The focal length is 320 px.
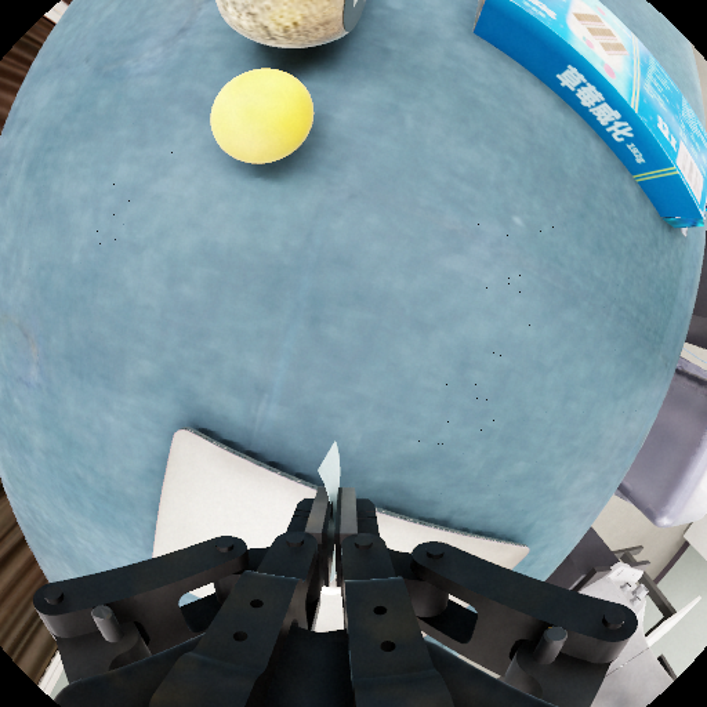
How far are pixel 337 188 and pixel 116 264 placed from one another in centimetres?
14.6

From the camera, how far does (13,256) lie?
147 millimetres

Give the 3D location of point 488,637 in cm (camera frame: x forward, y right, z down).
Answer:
(4.5, 3.0, 6.3)

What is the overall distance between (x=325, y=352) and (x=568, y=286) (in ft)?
0.524

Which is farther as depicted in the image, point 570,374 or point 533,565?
point 533,565

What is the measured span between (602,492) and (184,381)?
367mm

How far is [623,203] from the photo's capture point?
15.2 cm

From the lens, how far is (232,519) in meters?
0.190

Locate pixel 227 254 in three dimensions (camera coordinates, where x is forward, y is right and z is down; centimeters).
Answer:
(16.0, -7.0, -5.5)

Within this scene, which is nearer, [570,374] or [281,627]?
[281,627]

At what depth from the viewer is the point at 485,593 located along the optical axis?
1.95 inches

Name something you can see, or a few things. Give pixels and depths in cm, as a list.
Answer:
- blue box (664, 182): 12.1 cm
- yellow ball (278, 109): 10.1 cm

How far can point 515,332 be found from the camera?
0.574 feet

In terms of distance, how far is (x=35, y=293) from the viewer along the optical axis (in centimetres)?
15.7

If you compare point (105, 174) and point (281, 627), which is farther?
point (105, 174)

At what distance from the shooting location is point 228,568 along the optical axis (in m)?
0.061

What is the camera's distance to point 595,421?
0.195 m

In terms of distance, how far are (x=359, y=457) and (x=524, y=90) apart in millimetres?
267
